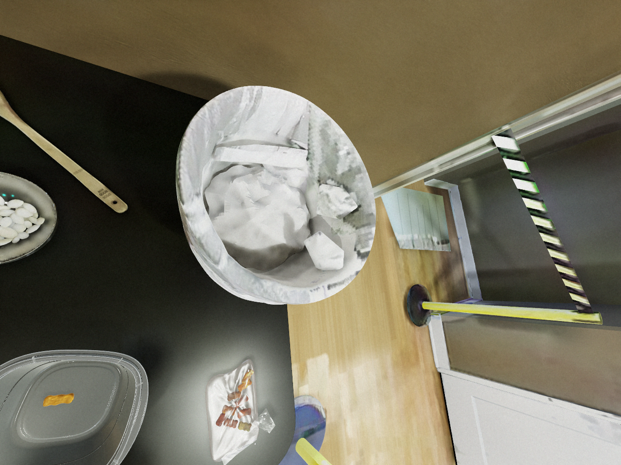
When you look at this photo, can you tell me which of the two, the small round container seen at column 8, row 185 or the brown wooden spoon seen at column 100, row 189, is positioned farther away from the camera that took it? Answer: The brown wooden spoon
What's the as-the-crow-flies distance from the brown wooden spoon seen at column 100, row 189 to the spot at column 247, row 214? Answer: 267 mm
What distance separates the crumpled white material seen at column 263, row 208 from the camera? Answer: 364 mm
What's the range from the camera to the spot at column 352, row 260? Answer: 329 mm
